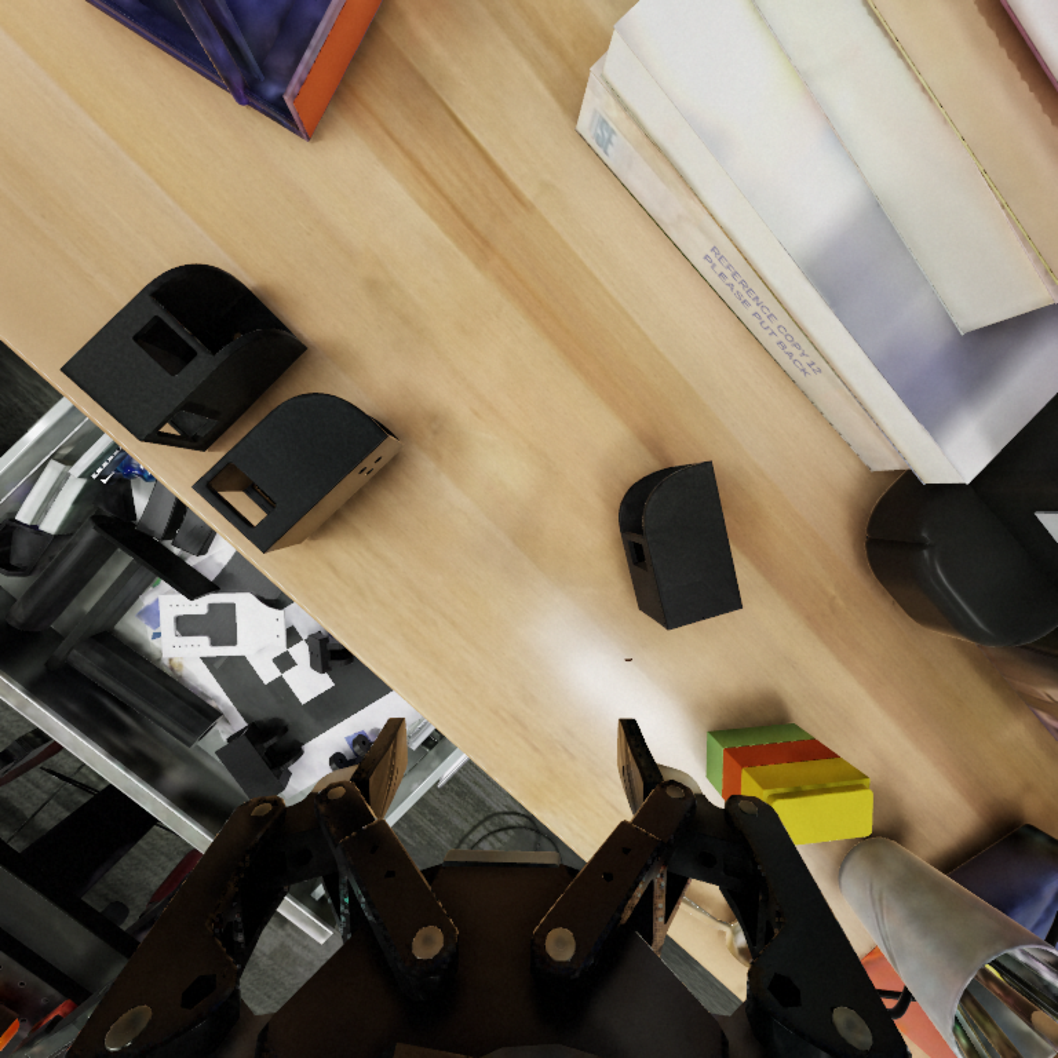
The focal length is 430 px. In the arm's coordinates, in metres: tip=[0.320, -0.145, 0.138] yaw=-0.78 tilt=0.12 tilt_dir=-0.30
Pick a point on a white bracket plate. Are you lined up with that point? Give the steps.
White bracket plate: at (258, 633)
Going straight down, the gripper lands at: (504, 652)
Error right in the picture ≈ -0.258 m
Error up in the picture ≈ -0.053 m (measured parallel to the ground, though from here the point appears above the landing spot)
Picture right, in the arm's axes = (cos(yaw), sin(yaw)) = (cos(-0.78), sin(-0.78)) = (0.711, -0.703)
Picture up, in the arm's axes = (-sin(yaw), cos(yaw)) = (0.703, 0.711)
Move = error right × picture right + error up × picture up = -0.258 × (0.711, -0.703) + (-0.053) × (0.703, 0.711) = (-0.221, 0.144) m
Goal = tip + move = (0.320, -0.145) + (-0.221, 0.144) = (0.099, -0.001) m
Distance to move = √((-0.221)² + 0.144²) = 0.264 m
Lined up (within 0.02 m)? 0.264 ≥ 0.02, so no
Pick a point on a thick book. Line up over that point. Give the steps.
Thick book: at (882, 139)
Going straight down, the gripper lands at: (504, 652)
Error right in the picture ≈ 0.164 m
Error up in the picture ≈ 0.255 m
Picture right, in the arm's axes = (cos(yaw), sin(yaw)) = (cos(-0.78), sin(-0.78)) = (0.711, -0.703)
Picture up, in the arm's axes = (-sin(yaw), cos(yaw)) = (0.703, 0.711)
Move = error right × picture right + error up × picture up = 0.164 × (0.711, -0.703) + 0.255 × (0.703, 0.711) = (0.296, 0.066) m
Goal = tip + move = (0.320, -0.145) + (0.296, 0.066) = (0.616, -0.079) m
Distance to move = √(0.296² + 0.066²) = 0.303 m
Lined up to begin with (within 0.02 m)? 0.303 ≥ 0.02, so no
